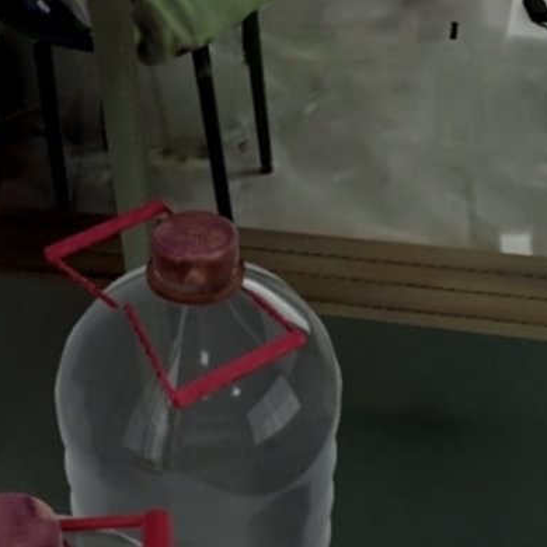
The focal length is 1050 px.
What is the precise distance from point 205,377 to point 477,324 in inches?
42.36

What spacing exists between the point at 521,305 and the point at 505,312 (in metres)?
0.04

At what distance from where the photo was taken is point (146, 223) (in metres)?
1.05

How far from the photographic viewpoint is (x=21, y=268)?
5.882 ft

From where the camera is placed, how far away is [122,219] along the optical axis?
81.9cm

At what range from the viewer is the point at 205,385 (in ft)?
2.19

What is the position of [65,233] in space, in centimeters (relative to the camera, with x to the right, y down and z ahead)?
(-38.8, -7.5, 195.1)

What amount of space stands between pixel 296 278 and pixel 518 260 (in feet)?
1.42

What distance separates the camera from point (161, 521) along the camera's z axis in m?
0.58

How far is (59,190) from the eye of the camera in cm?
204.7

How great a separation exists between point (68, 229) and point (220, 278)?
1313 millimetres

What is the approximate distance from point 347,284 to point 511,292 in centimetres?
28.2

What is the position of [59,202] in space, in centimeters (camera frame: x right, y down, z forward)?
(-42.2, -14.0, 206.6)

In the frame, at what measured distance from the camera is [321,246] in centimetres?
195.8

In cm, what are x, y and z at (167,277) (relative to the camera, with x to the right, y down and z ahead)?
(-7.2, 0.2, 70.8)

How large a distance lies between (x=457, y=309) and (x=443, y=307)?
0.02m

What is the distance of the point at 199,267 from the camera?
69.7 cm

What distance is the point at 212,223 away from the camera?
72.4cm
